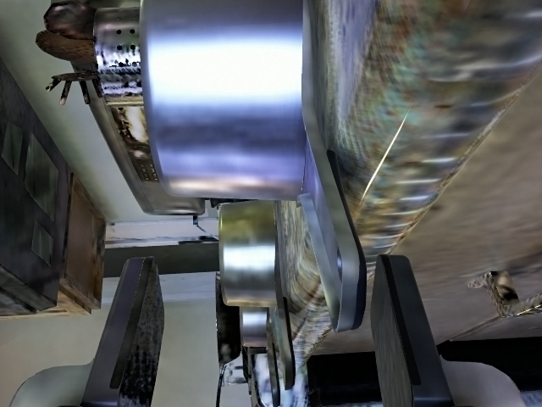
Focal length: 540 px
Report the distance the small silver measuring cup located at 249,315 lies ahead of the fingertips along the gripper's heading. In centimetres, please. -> 22.8 cm
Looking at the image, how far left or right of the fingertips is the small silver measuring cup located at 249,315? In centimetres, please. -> 1.8 cm left
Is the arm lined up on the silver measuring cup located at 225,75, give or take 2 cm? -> Nope
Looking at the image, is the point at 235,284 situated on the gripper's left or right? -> Left
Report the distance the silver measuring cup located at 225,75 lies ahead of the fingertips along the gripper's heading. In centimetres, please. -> 4.7 cm
